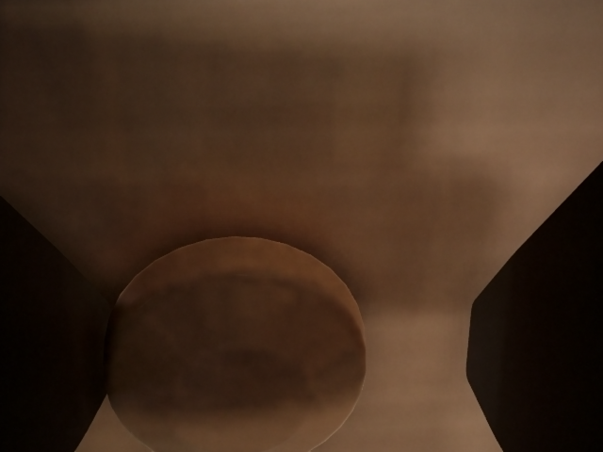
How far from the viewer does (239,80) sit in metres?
0.085

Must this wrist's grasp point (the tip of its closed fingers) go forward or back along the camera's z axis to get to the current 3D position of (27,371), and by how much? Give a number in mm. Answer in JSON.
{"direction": "back", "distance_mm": 26}

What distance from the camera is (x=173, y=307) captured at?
0.237 ft

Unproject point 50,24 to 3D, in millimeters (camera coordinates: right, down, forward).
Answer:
(-32, -26, 79)

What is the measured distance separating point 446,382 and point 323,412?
42 millimetres

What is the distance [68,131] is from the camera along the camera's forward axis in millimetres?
86

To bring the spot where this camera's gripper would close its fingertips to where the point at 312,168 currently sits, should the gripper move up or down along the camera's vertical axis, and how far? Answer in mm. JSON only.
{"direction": "up", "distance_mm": 24}

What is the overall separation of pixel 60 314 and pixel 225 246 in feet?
0.066

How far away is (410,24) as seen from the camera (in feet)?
0.274

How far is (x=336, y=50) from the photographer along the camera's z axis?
0.084 metres

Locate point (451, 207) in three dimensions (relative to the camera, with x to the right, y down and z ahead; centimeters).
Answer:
(2.4, -0.3, 9.7)

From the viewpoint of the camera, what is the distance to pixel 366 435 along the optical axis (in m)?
0.119

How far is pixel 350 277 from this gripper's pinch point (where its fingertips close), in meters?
0.019

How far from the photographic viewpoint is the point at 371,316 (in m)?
0.106

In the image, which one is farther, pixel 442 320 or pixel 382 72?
pixel 442 320

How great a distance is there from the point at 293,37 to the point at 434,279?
1.83 inches

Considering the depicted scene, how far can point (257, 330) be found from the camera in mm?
72

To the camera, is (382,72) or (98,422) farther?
(98,422)

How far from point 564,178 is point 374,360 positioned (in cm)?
4.4

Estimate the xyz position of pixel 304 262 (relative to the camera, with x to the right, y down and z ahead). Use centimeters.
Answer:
(0.0, 0.5, 7.7)

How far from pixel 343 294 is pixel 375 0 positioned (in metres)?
0.039

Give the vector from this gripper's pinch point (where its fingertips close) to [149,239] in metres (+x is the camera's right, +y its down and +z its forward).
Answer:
(-0.022, -0.013, 0.008)

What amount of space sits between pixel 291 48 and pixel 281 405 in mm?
47

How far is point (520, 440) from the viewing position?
6.7cm
